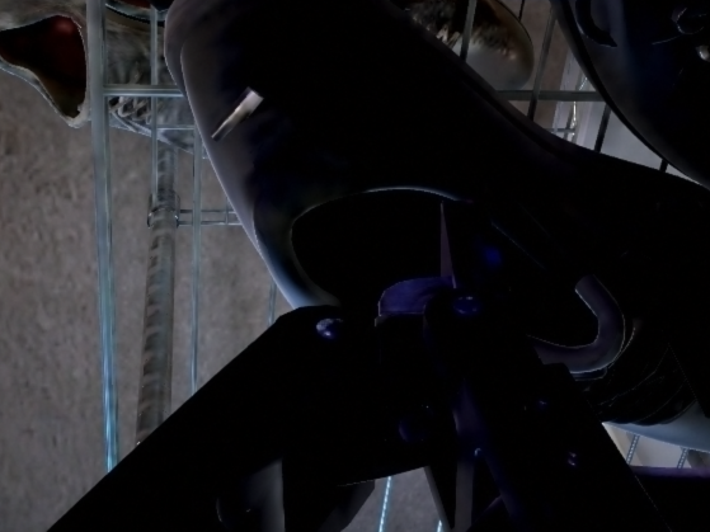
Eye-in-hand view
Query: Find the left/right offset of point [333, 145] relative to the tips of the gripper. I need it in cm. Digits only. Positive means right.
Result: -5
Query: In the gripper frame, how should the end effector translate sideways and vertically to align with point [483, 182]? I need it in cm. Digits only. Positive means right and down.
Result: [-1, 2]
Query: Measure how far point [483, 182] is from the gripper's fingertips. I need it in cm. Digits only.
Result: 10
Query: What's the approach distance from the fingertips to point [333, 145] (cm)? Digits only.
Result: 6
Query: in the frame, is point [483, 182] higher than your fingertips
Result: yes
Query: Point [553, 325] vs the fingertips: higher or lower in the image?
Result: lower
